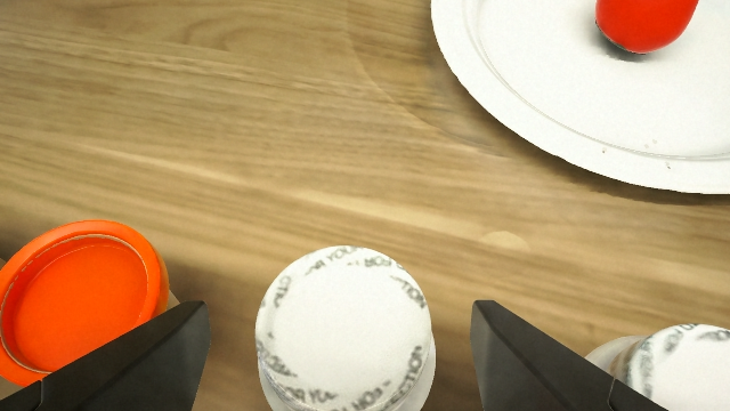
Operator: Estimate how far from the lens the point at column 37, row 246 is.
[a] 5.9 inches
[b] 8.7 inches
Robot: [a] 5.9 inches
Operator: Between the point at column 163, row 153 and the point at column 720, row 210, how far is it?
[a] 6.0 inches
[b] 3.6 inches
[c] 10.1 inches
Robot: [c] 10.1 inches
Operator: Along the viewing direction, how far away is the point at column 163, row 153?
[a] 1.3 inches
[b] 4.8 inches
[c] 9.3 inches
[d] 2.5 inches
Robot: [c] 9.3 inches
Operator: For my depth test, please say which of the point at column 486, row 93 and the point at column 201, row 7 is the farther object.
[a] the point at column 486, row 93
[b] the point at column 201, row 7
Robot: [b] the point at column 201, row 7
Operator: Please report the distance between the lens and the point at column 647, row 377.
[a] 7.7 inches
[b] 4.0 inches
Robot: [b] 4.0 inches
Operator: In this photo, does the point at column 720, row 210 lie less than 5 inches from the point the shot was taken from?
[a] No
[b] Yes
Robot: [a] No
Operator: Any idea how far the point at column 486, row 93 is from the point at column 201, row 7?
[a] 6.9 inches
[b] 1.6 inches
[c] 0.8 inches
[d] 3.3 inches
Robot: [a] 6.9 inches
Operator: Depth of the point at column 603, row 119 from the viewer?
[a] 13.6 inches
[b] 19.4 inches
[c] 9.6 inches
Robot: [c] 9.6 inches
